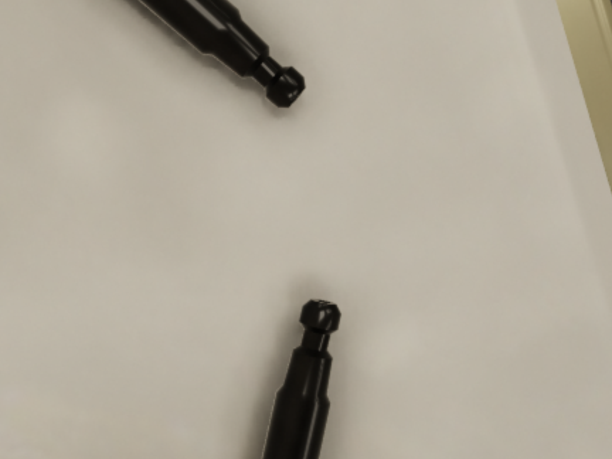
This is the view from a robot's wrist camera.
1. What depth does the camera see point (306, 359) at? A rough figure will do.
I'd say 15cm.
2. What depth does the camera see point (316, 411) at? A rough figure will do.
I'd say 15cm.
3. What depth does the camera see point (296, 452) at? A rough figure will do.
I'd say 15cm.
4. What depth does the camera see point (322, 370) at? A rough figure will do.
I'd say 15cm.
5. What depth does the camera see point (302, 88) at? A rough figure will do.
I'd say 15cm.
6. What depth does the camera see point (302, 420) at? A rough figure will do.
I'd say 15cm.
